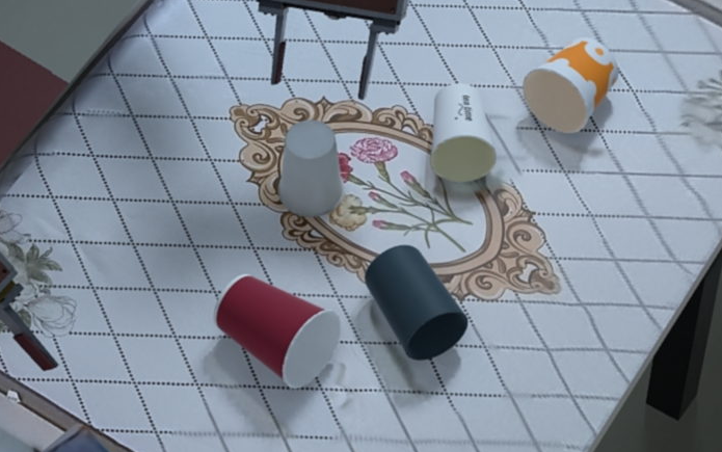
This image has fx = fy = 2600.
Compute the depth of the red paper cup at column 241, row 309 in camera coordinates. About 8.5 feet.
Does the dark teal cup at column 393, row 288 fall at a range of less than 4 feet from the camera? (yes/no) No.
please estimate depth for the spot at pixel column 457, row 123 About 9.0 feet.
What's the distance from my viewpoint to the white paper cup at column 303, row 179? About 8.9 feet.
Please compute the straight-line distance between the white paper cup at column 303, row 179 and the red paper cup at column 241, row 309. About 0.6 feet.
